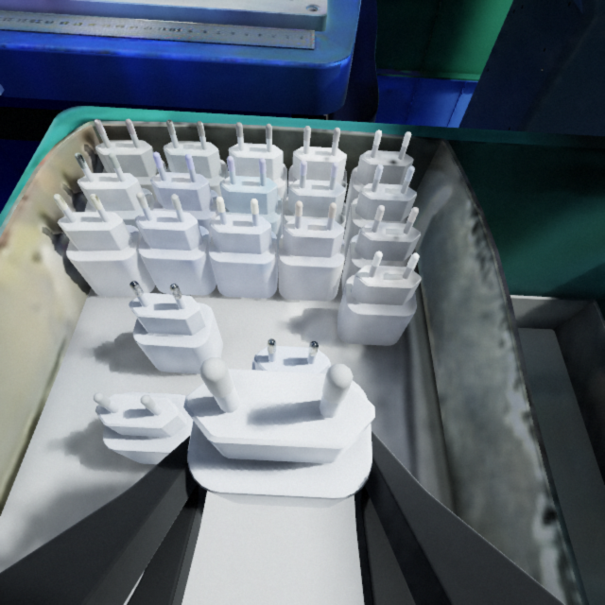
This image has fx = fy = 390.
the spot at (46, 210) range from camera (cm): 22.9
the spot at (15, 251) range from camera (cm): 20.8
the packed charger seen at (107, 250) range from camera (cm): 23.1
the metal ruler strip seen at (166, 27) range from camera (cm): 28.6
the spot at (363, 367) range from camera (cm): 24.5
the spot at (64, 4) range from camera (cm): 28.5
